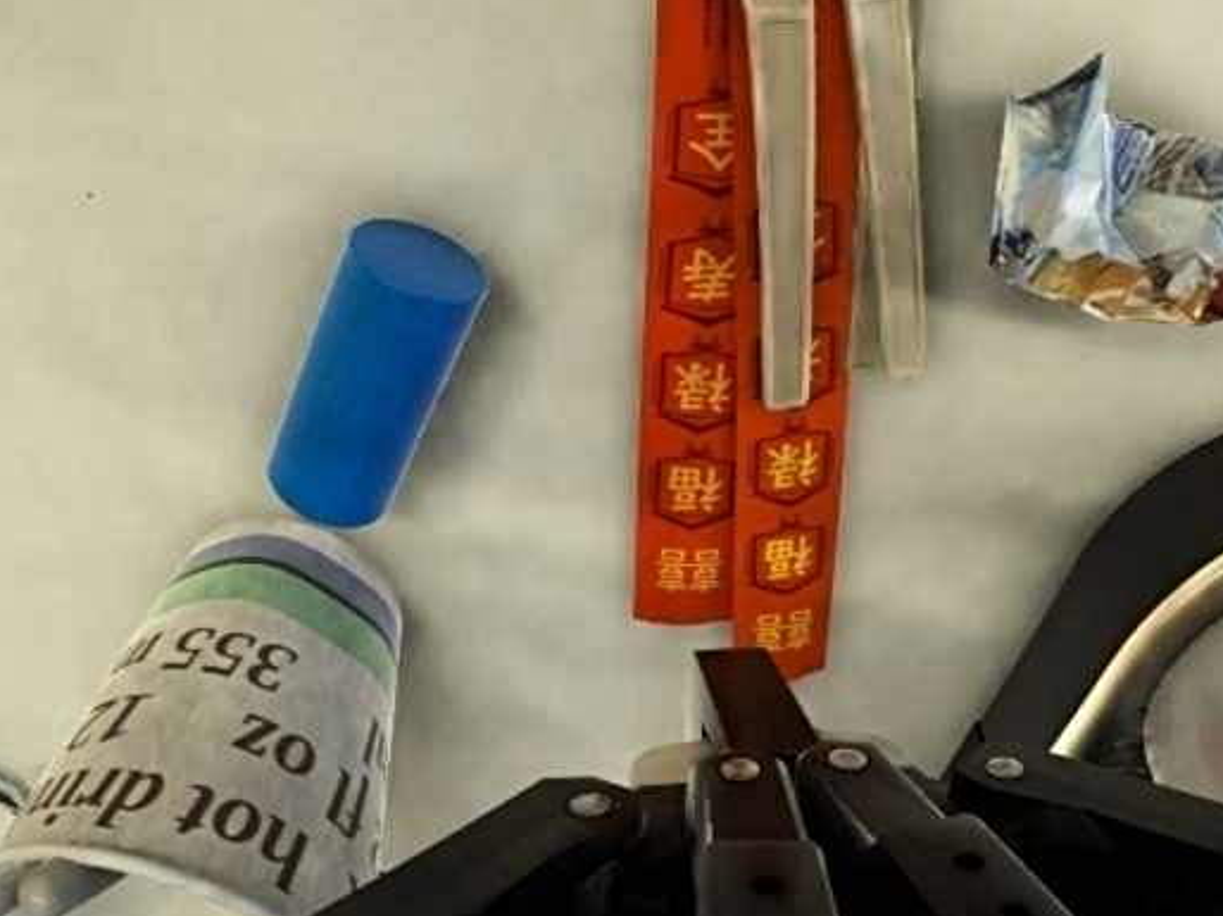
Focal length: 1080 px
Q1. Measure the blue block seen at [331, 460] for me, longest side. Use cm.
A1. 6.6

Q2. I'd like to know the width of the blue block seen at [331, 460]. Use cm.
A2. 2.9

